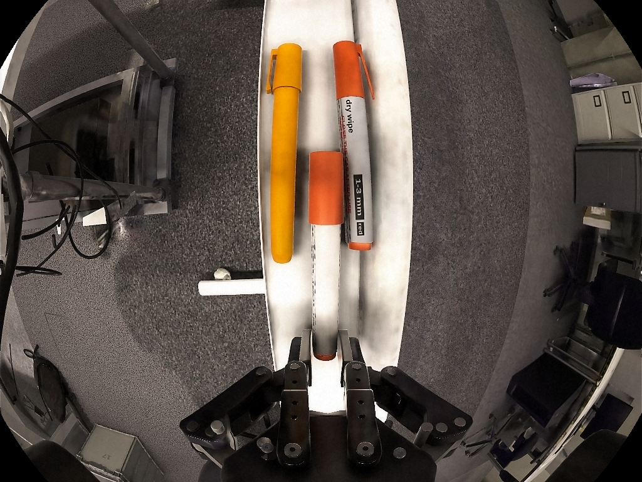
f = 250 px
Query: At what distance from the camera does the yellow marker located at (281,233) appear? Answer in centimetres. Reply in plain English.
Result: About 14.2 centimeters from the camera.
Query: So is the surface at (204,212) further from the camera than 100 centimeters, would you say?
Result: no
Query: If I'm looking through this camera, how far away is the orange capped marker located at (328,299)? Answer in centimetres. Reply in plain English.
Result: About 14.9 centimeters from the camera.
